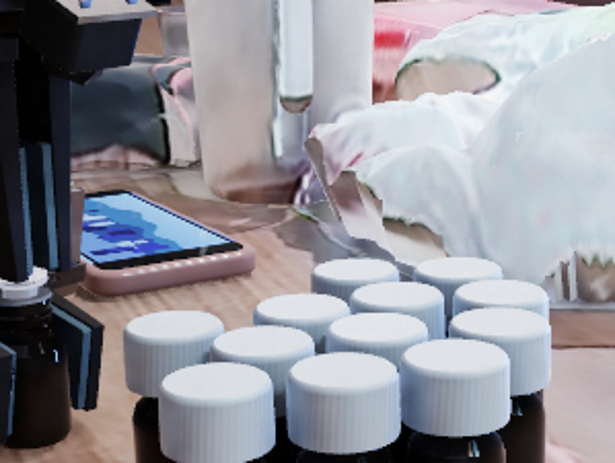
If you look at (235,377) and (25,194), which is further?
(25,194)

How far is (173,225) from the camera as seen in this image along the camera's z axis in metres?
0.658

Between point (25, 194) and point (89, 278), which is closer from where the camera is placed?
point (25, 194)

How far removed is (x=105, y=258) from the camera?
60.1cm

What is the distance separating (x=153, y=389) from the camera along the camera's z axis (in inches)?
14.10

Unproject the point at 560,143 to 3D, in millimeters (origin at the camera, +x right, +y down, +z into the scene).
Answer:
(97, -34, 522)

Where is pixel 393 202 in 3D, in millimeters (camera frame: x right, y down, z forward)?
(37, -12, 588)

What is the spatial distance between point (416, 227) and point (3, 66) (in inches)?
9.03

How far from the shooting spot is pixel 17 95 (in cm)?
41.2

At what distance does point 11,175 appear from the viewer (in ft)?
1.298

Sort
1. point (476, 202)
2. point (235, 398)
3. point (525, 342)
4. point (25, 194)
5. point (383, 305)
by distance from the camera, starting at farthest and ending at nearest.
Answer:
point (476, 202) > point (25, 194) > point (383, 305) > point (525, 342) > point (235, 398)

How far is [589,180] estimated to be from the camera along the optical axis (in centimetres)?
51.6

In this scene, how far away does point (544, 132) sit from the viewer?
20.68 inches

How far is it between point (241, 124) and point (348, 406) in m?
0.436

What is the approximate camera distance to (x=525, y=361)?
13.75 inches

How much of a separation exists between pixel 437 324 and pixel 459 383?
6.0 cm
